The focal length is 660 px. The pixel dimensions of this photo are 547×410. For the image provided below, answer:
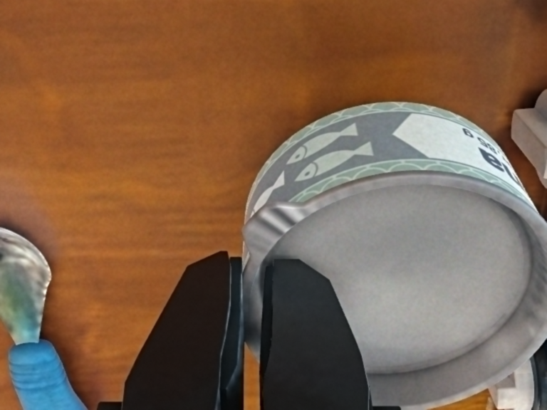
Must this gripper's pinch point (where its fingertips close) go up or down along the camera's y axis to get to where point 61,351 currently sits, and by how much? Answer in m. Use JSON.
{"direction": "down", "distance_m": 0.037}

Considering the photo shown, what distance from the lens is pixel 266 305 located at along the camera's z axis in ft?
0.402

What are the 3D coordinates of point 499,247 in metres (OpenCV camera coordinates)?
(0.047, 0.009, 0.137)

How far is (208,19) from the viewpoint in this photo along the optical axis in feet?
0.572

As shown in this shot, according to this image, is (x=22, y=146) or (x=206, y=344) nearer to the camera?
(x=206, y=344)

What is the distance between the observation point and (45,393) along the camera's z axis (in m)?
0.233

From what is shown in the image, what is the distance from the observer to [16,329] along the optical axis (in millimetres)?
227

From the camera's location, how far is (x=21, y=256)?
0.218m

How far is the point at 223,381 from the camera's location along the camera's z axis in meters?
0.103

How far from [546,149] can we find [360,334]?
6.6 centimetres

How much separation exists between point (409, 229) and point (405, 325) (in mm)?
28

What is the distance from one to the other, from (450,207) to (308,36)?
70mm

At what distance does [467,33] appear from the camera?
0.580ft

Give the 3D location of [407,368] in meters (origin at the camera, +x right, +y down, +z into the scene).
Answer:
(0.032, 0.039, 0.158)

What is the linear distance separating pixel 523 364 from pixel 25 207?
169mm

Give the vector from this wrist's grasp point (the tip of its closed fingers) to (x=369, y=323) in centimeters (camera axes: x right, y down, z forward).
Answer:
(2.6, 0.9, 0.9)

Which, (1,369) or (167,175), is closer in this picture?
(167,175)

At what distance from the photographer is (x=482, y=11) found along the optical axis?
173 millimetres

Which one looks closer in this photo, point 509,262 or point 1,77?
point 509,262

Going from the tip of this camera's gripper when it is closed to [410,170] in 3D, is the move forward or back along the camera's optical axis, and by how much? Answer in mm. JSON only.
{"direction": "back", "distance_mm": 23}

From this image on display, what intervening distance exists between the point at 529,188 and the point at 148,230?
122mm

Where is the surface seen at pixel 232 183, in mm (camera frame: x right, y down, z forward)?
(-13, -7, 204)

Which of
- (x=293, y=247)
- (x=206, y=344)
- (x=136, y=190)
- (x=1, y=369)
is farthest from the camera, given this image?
(x=1, y=369)

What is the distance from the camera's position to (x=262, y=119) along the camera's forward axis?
191 millimetres

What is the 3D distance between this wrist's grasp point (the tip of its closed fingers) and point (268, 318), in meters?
0.021

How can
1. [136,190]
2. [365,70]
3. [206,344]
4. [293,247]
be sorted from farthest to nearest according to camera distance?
[136,190] > [365,70] > [293,247] > [206,344]

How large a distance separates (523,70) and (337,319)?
106 millimetres
